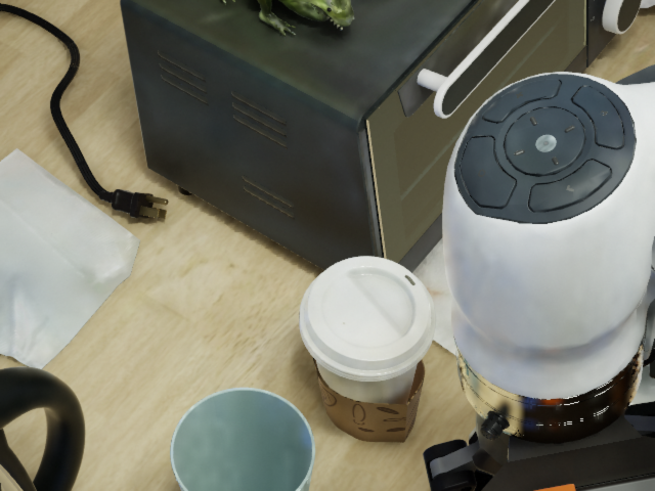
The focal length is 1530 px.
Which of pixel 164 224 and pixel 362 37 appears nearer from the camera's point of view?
pixel 362 37

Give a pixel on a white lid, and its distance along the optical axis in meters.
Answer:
(399,311), 1.002 meters

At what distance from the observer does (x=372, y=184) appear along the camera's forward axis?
103.0 cm

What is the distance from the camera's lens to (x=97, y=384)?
43.67 inches

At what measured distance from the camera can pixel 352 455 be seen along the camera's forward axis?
107.0 centimetres

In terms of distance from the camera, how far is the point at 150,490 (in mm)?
1056

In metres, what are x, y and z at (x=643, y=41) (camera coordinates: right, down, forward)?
(0.270, -0.175, 1.309)

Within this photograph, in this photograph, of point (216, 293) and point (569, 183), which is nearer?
point (569, 183)

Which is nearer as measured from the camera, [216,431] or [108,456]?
[216,431]

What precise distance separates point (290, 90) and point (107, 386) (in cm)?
26.4

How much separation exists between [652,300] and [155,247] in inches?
22.61

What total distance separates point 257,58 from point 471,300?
42.4cm

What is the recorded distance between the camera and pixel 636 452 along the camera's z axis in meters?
0.70

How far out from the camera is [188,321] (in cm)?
114.1

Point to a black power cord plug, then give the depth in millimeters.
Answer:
[143,199], 1185 millimeters

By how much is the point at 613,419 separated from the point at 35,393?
345 mm

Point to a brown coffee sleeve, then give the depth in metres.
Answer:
(402, 417), 1.040 metres

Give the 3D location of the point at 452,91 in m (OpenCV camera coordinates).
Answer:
(0.082, -0.100, 0.996)

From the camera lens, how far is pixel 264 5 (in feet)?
3.36

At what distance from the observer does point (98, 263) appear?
1172 millimetres
